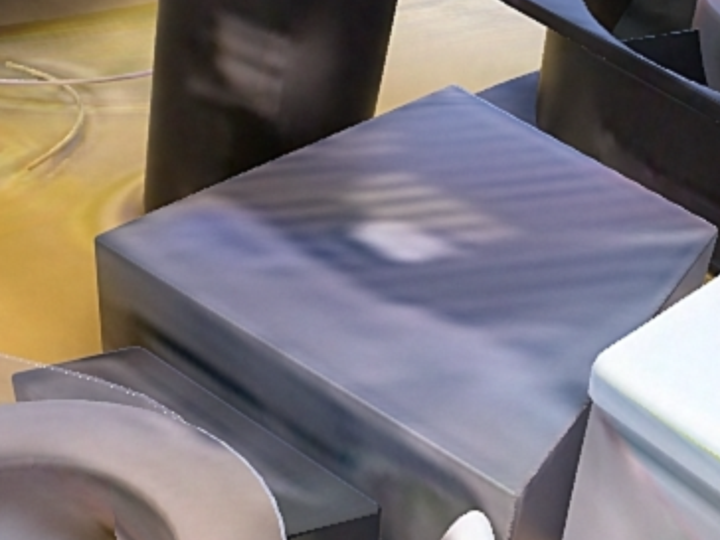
<question>What's the distance to pixel (600,153) from the camera position?</question>
<answer>about 28.8 cm</answer>
<question>What's the distance to pixel (271,244) from the camera position?</question>
<answer>about 21.5 cm</answer>
<question>What's the distance to pixel (331,115) from the camera position?</question>
<answer>about 26.0 cm</answer>
<question>What's the distance to pixel (414,88) from the camera position?</question>
<answer>about 34.2 cm</answer>
<question>What's the distance to pixel (349,299) from the camera position?</question>
<answer>about 20.3 cm</answer>
